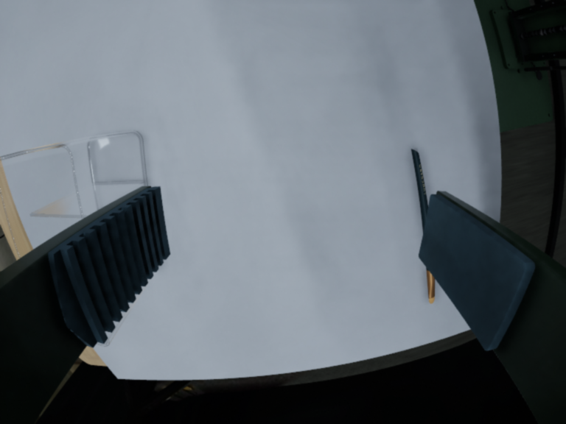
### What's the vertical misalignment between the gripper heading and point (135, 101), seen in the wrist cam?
5.0 centimeters up

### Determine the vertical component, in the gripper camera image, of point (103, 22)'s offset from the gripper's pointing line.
12.5 centimeters up

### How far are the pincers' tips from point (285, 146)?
12.2 centimeters

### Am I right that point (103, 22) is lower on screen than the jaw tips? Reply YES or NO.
NO

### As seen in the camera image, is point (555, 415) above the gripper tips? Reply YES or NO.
NO

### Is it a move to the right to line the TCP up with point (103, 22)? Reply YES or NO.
NO

